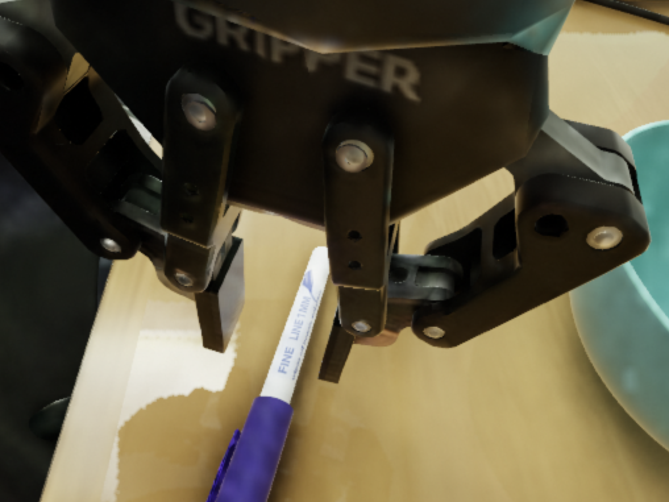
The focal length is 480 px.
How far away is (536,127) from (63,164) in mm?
95

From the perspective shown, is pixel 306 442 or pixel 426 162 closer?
pixel 426 162

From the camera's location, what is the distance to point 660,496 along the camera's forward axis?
0.172 meters

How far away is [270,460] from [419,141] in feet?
0.385

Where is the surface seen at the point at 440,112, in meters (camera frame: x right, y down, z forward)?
(0.017, -0.022, 0.076)

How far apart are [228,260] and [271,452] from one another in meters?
0.065

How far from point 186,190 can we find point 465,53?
0.056 meters

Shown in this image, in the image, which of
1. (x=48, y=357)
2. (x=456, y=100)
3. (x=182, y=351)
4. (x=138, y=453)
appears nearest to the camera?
(x=456, y=100)

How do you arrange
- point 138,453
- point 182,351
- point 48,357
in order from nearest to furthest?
1. point 138,453
2. point 182,351
3. point 48,357

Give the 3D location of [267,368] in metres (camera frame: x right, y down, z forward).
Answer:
(-0.026, 0.046, 0.188)

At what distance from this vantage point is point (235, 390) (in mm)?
181

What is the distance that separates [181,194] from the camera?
0.314 ft

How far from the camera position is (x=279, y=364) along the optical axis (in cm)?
17.6

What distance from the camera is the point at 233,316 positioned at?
0.158 meters

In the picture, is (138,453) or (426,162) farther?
(138,453)

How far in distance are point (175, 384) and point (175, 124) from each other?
0.408ft

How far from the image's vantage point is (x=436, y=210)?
0.840 ft

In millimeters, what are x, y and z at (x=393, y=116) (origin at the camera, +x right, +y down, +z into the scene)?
(10, -22, 78)

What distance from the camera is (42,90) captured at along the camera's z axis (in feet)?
0.298

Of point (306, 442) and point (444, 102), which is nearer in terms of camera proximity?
point (444, 102)

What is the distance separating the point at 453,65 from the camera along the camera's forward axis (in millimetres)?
70

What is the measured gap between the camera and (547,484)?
17.1 cm

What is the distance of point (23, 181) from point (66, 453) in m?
0.316
